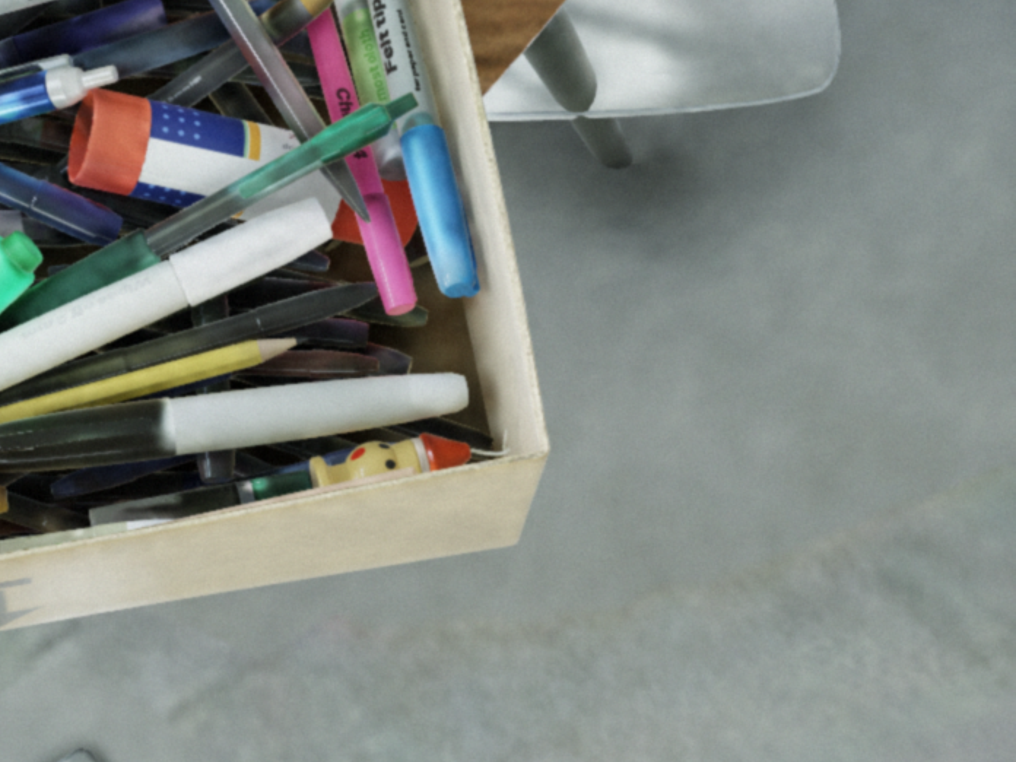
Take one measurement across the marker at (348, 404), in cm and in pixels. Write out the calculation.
Actual size: about 8.1 cm
Endpoints: (173, 426), (468, 390)
Size in the image = sqrt((468 - 173)^2 + (426 - 390)^2) = 297 px
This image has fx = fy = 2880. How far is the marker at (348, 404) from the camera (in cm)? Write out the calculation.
Depth = focal length * actual size / size in the image = 2880 * 8.1 / 297 = 78.5 cm
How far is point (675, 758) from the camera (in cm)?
127.5
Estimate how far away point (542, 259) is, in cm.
133.3
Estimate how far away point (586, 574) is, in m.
1.292
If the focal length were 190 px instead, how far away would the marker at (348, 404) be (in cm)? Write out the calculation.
Depth = focal length * actual size / size in the image = 190 * 8.1 / 297 = 5.2 cm
